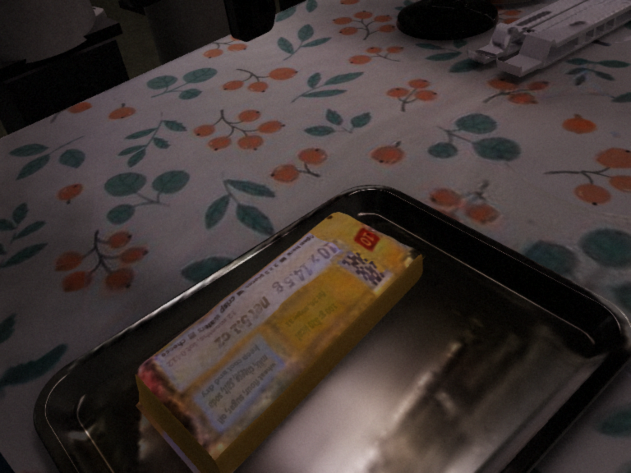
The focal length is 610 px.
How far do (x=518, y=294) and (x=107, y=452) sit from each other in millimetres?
238

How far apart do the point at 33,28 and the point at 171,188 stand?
0.351m

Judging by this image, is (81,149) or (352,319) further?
(81,149)

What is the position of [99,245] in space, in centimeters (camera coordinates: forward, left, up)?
(43.7, 15.5, -0.7)

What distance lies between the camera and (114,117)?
1.922ft

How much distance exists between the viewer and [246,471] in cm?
28.7

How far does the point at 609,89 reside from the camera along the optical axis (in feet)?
1.699

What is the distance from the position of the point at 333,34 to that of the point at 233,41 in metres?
0.115

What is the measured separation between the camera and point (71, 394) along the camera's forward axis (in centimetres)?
32.8

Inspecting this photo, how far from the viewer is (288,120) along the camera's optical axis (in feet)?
1.779

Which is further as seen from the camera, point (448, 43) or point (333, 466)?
point (448, 43)

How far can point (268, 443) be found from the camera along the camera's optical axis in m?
0.297

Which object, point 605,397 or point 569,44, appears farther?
point 569,44

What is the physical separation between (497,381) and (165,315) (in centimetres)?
18.8

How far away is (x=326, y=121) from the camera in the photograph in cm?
53.2

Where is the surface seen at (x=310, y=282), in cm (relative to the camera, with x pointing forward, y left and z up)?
(34.6, 0.3, -2.6)

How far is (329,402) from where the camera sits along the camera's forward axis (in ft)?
1.019
